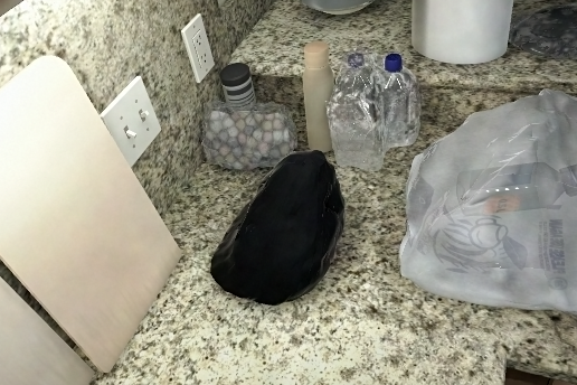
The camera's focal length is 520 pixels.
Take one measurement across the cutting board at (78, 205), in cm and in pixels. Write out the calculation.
True size ≈ 23.3 cm
Edges: (9, 268), (127, 162)
Apparent size = √((127 - 9)² + (268 - 162)²) = 159 px
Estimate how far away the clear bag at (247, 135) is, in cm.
104.0
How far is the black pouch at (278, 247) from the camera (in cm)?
81.3
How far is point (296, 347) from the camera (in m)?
0.743
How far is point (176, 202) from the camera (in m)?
1.023
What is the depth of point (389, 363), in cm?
70.0
